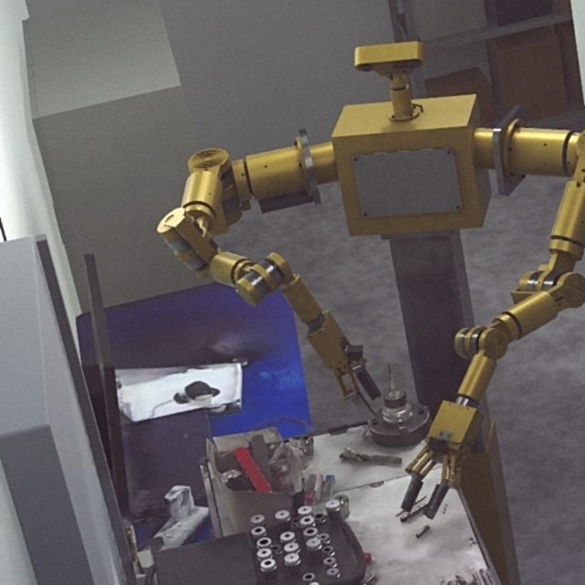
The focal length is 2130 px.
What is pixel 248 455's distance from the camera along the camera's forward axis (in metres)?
4.49

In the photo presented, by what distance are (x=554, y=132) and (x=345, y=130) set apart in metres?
0.46

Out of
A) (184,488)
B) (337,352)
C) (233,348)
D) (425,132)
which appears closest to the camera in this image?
(337,352)

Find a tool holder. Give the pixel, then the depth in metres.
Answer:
[388,414], 4.544 metres

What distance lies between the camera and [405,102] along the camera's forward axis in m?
4.73

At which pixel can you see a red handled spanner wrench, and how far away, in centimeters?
(249, 465), 446.5 centimeters

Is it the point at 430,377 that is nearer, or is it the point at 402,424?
the point at 402,424

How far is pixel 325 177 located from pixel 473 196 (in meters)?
0.34

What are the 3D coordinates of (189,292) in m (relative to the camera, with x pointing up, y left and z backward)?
(0.001, 0.292, -6.061)

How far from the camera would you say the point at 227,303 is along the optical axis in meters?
5.96

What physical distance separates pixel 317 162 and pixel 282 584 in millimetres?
1112

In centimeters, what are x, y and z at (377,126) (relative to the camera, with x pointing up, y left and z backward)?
(36.8, -19.0, -473.6)

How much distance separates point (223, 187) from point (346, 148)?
0.30 metres

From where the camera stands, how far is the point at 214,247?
4.55 m

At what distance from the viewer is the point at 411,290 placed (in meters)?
4.90

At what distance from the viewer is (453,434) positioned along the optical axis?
166.40 inches

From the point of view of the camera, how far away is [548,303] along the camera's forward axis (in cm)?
440.2

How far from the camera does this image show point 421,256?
15.903 feet

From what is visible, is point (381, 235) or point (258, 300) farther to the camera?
point (381, 235)
